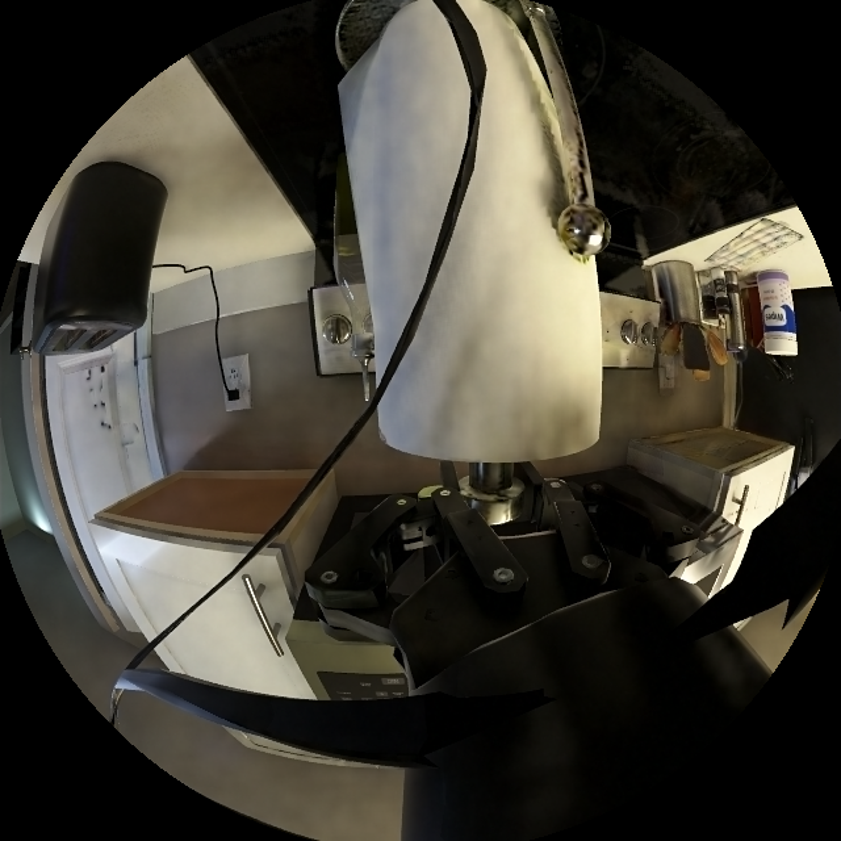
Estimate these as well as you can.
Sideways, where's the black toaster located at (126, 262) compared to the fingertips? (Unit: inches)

left by 13.8

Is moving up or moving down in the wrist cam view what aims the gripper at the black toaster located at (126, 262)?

up

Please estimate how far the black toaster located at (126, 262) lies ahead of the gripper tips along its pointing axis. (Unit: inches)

2.0

